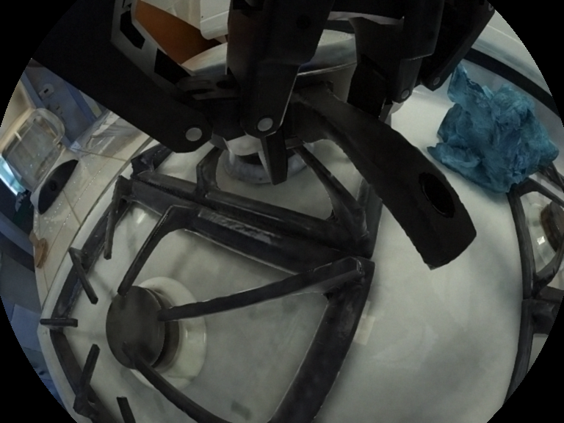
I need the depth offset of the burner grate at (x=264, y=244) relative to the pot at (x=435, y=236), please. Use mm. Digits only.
77
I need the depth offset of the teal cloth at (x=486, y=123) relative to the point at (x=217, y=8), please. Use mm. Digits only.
-107
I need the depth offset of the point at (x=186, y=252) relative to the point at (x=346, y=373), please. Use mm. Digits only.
91
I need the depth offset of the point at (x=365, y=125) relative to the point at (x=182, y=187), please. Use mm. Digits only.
-94
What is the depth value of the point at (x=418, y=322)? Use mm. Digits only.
84
